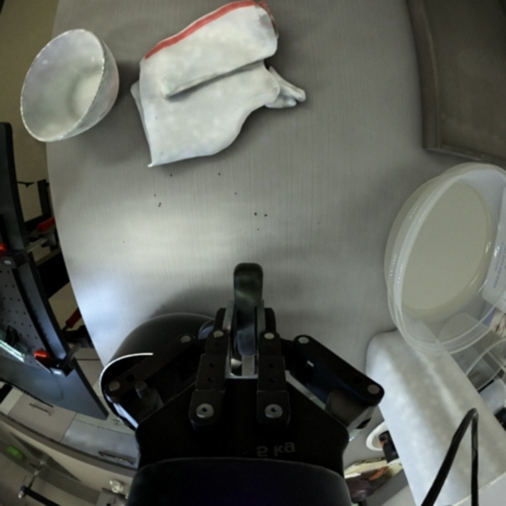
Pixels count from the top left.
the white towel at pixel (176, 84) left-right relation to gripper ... Left
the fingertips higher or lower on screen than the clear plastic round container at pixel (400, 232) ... Lower
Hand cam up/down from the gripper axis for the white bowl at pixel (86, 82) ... Up
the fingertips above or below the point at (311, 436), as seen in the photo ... Above
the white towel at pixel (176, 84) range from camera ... 0.209 meters
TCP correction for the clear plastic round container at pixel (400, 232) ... 0.162 meters right, then 0.040 meters up
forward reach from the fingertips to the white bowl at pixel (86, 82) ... 0.131 meters
